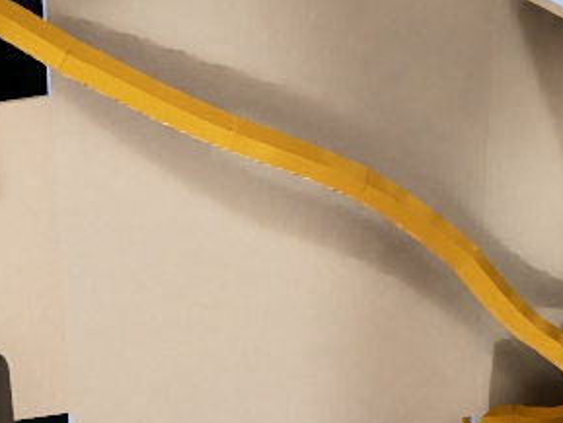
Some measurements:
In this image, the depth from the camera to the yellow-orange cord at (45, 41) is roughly 13 centimetres.
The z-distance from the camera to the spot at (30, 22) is 13 centimetres.
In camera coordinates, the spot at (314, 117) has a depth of 15 centimetres.
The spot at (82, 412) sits 15 centimetres from the camera.
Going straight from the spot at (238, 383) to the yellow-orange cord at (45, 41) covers 5 centimetres.
